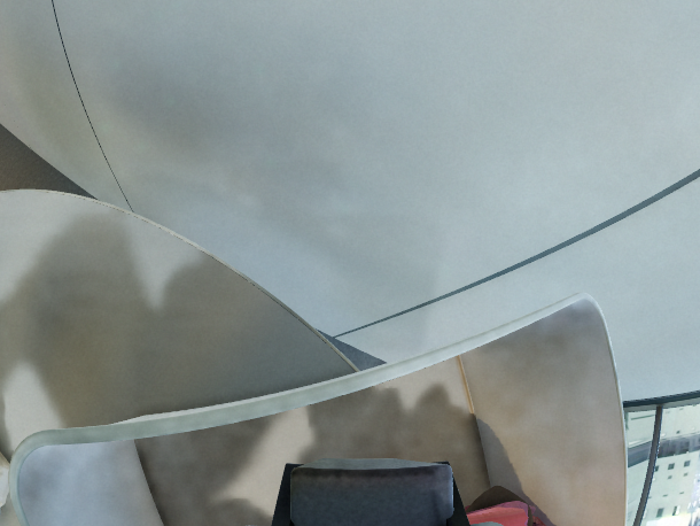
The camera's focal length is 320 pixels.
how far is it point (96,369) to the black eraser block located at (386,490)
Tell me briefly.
Roughly 23.3 centimeters in a straight line.

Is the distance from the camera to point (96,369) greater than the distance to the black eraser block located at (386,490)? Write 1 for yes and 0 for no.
1

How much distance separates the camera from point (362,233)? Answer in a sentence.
It's roughly 55.9 centimeters from the lens.

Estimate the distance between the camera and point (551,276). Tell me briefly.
Estimated at 44.0 centimeters.

